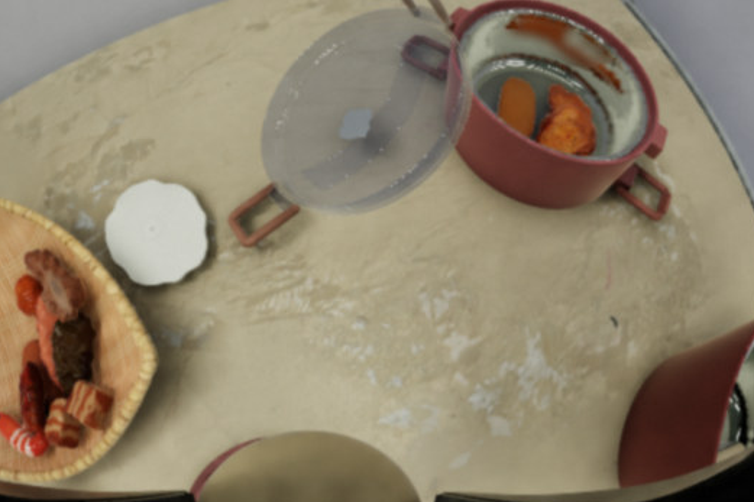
Could you work out the full three-part move from my fingertips to the clear lid at (382, 62)? Round it. -> 0.04 m to the right, 0.14 m up and 0.19 m forward, relative to the hand.
What's the depth of the red shrimp at (10, 426) in this frame? Round it. -> Looks like 0.21 m.
Give the lateral move that would center the gripper on the red shrimp at (10, 426). Round it. -> 0.22 m to the left, approximately.
